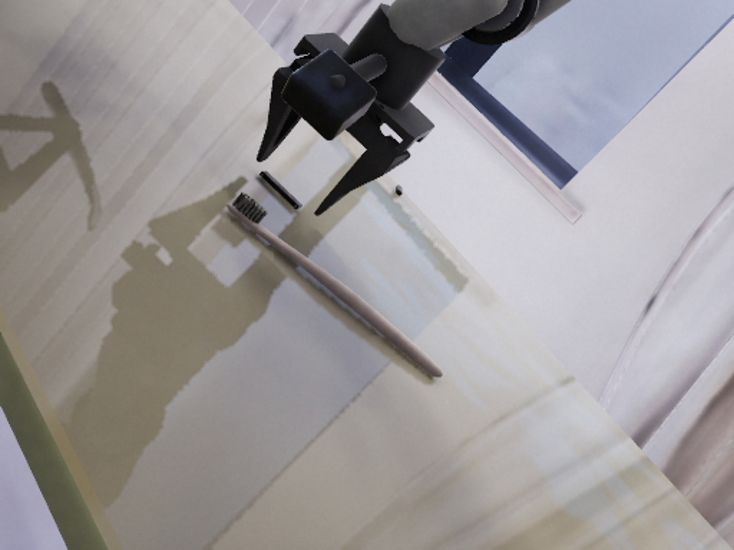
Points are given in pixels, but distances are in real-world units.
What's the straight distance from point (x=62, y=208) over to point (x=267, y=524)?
161 millimetres
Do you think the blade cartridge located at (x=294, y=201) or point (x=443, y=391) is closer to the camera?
point (x=443, y=391)
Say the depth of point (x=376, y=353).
495 millimetres
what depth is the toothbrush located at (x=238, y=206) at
492 millimetres
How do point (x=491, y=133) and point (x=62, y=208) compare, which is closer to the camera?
point (x=62, y=208)
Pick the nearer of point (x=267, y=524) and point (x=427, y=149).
point (x=267, y=524)
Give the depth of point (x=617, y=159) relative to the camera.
1768 millimetres
